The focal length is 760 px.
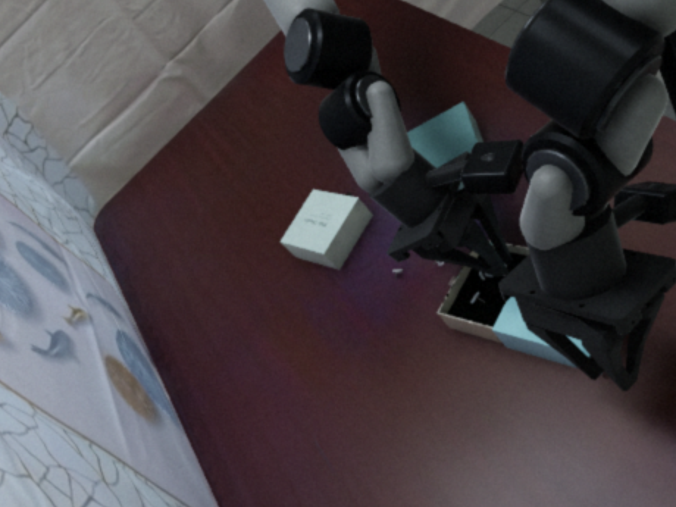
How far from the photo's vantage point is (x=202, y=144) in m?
1.237

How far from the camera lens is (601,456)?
0.618m

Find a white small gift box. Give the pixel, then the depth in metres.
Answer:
(337, 225), 0.891 metres

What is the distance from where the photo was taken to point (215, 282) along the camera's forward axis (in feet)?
3.334

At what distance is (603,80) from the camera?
15.43 inches

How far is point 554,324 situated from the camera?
535 millimetres

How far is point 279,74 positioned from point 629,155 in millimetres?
865

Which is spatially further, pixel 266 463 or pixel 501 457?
pixel 266 463

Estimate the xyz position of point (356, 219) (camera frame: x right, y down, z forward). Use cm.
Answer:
(2.1, -3.9, 90.3)

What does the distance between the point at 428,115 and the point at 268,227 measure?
0.825 ft

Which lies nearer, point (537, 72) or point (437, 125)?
point (537, 72)

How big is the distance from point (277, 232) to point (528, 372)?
42.0cm

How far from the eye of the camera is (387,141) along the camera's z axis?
652mm

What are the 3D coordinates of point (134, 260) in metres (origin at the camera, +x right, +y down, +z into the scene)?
(-0.312, 0.011, 1.157)

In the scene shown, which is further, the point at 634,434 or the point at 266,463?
the point at 266,463

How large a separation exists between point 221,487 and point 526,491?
13.30 inches

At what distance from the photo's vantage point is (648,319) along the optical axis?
1.772ft

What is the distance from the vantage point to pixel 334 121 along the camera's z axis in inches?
26.34
